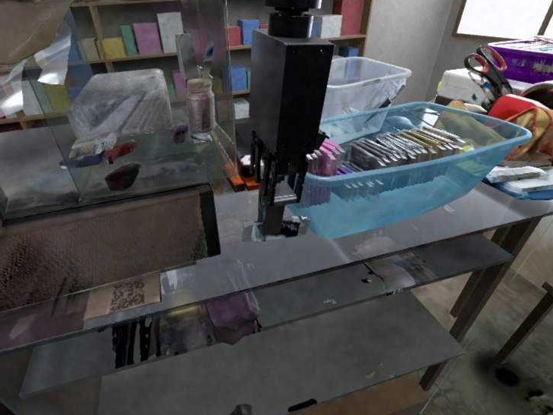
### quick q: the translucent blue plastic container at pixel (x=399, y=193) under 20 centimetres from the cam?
no

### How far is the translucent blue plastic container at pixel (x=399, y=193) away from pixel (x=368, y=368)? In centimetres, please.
~68.0 centimetres

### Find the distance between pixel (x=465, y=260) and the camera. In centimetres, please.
~75.6 centimetres

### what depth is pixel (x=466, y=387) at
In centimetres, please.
~132.2 centimetres

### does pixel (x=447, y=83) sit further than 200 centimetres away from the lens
no

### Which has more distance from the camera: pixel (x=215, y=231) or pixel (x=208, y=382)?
pixel (x=208, y=382)

